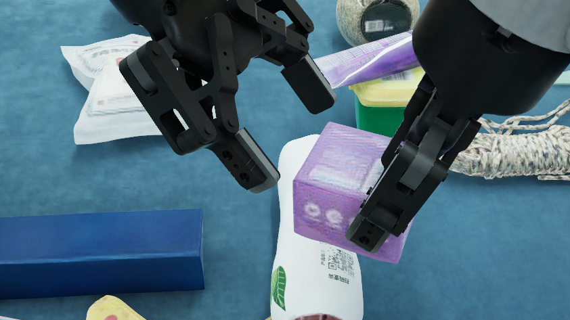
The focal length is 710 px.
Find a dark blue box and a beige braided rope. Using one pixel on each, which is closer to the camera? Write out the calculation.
Dark blue box: pixel (59, 253), depth ~ 51.1 cm
Beige braided rope: pixel (503, 150), depth ~ 64.3 cm
Depths: 51.1 < 64.3
Answer: dark blue box
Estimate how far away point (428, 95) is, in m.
0.370
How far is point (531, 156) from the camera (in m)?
0.645
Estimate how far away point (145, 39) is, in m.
0.768
